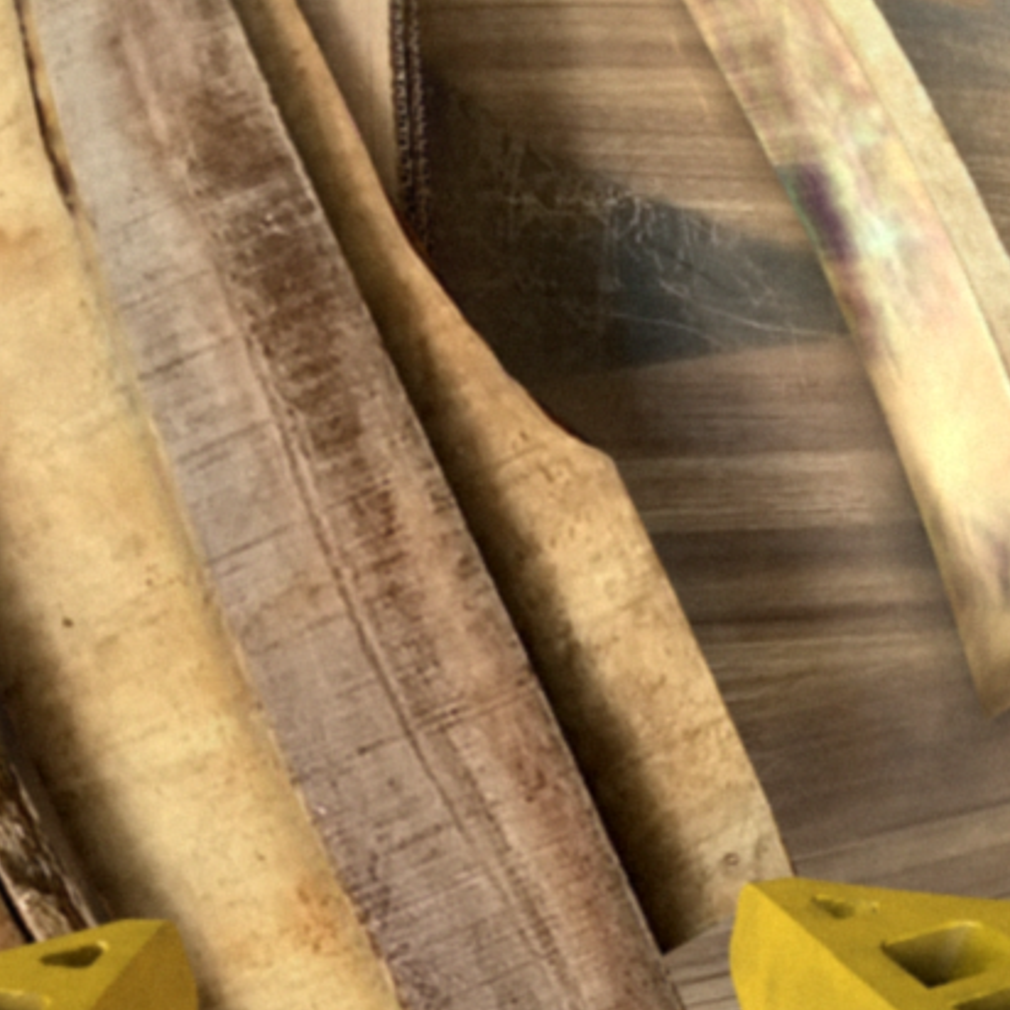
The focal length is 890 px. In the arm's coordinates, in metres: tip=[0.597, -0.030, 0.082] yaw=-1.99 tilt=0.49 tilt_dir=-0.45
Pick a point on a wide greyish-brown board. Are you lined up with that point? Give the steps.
Wide greyish-brown board: pixel (422, 861)
Going straight down, the gripper lands at: (442, 780)
Error right in the picture ~ -0.007 m
Error up in the picture ~ -0.022 m
Picture right, in the arm's axes = (cos(yaw), sin(yaw)) = (cos(-1.99), sin(-1.99)) = (-0.407, -0.913)
Picture up, in the arm's axes = (-sin(yaw), cos(yaw)) = (0.913, -0.407)
Move = error right * picture right + error up * picture up = -0.007 * (-0.407, -0.913) + (-0.022) * (0.913, -0.407) = (-0.017, 0.015) m
Goal = tip + move = (0.597, -0.030) + (-0.017, 0.015) = (0.580, -0.015) m
Distance to move = sqrt((-0.017)**2 + 0.015**2) = 0.023 m
Lined up (within 0.02 m)? 0.023 >= 0.02, so no
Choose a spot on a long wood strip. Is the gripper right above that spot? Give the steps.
Long wood strip: pixel (920, 351)
Going straight down, the gripper lands at: (442, 780)
Error right in the picture ~ 0.215 m
Error up in the picture ~ 0.143 m
Picture right, in the arm's axes = (cos(yaw), sin(yaw)) = (cos(-1.99), sin(-1.99)) = (-0.407, -0.913)
Picture up, in the arm's axes = (-sin(yaw), cos(yaw)) = (0.913, -0.407)
Move = error right * picture right + error up * picture up = 0.215 * (-0.407, -0.913) + 0.143 * (0.913, -0.407) = (0.043, -0.254) m
Goal = tip + move = (0.597, -0.030) + (0.043, -0.254) = (0.640, -0.284) m
Distance to move = sqrt(0.043**2 + (-0.254)**2) = 0.258 m
Lined up (within 0.02 m)? 0.258 >= 0.02, so no
